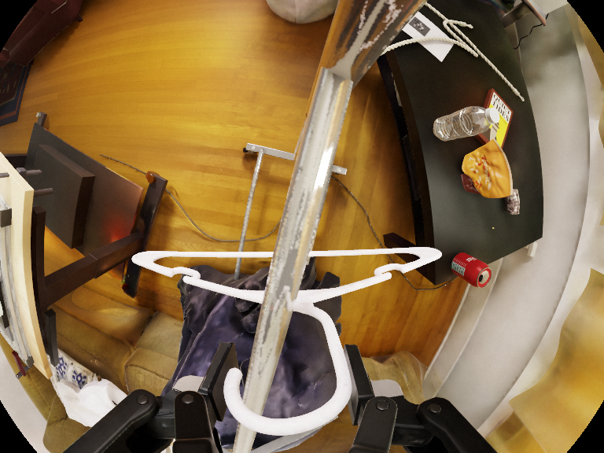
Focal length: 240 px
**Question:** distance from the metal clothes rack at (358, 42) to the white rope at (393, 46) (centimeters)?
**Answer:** 55.9 centimeters

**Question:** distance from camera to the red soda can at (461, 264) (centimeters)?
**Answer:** 52.4 centimeters

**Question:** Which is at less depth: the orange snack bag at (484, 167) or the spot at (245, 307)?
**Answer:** the orange snack bag at (484, 167)

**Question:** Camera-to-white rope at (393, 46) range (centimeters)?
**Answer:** 43.3 centimeters

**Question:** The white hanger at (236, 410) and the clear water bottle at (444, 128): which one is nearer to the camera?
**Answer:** the white hanger

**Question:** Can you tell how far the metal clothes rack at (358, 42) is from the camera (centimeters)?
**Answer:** 6.4 centimeters

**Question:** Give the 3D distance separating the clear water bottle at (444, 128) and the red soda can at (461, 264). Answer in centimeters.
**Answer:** 34.2 centimeters

